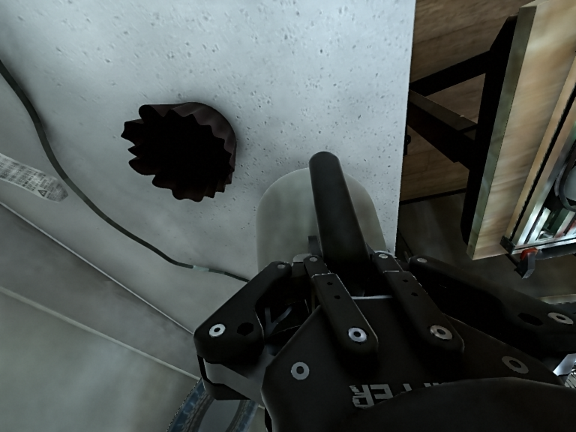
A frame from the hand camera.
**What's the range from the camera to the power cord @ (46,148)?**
27.1cm

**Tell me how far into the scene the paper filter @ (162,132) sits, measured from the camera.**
26.6cm

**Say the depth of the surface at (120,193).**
33.7cm

